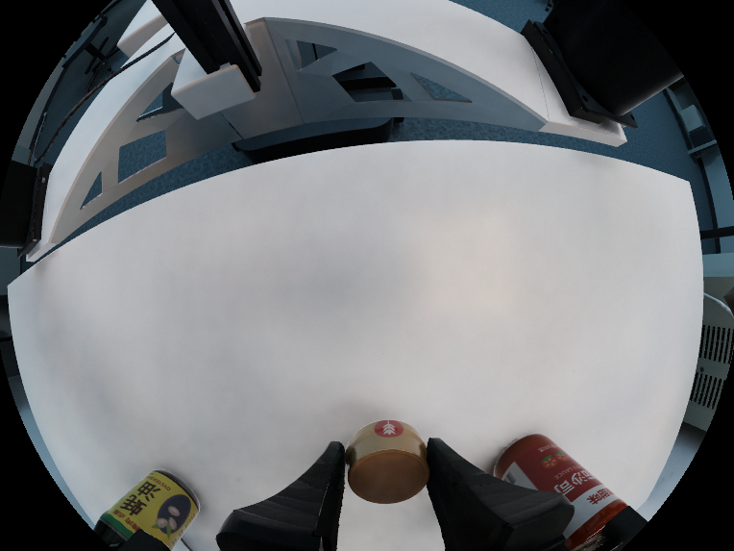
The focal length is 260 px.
What's the depth of point (311, 480) in this frame? Use mm.
=> 62
Tell me the distance from the viewpoint to point (388, 124). Use mm.
=> 716
Measure point (467, 55) to point (388, 124), straight line. Use mm.
=> 678
What's the distance to point (96, 202) from the camera position? Use mm.
=> 160
Let me check the distance from point (326, 130) to point (311, 480). Use mm.
=> 816
Distance from camera to point (326, 130): does it exceed 1000 millimeters?
=> no
Point (403, 263) vs point (231, 128): is the first one nearer the camera?
=> yes
